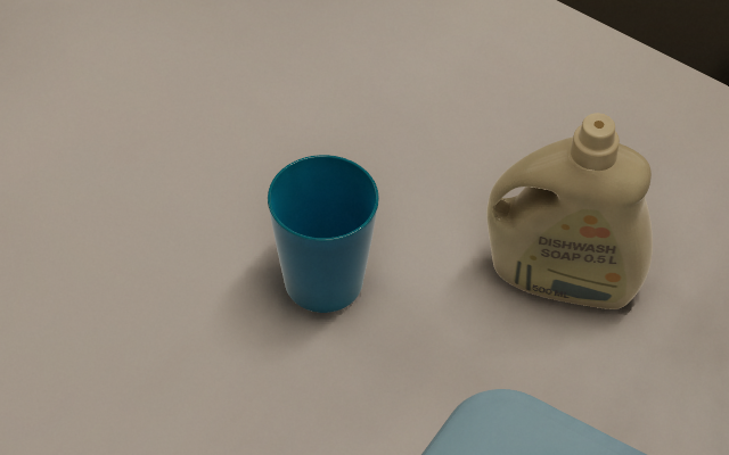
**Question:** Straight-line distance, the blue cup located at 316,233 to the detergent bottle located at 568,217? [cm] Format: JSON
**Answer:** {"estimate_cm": 10.5}

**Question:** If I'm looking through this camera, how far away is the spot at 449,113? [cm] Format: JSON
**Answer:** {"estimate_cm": 71.3}

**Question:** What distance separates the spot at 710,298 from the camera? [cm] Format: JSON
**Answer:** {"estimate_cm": 65.4}

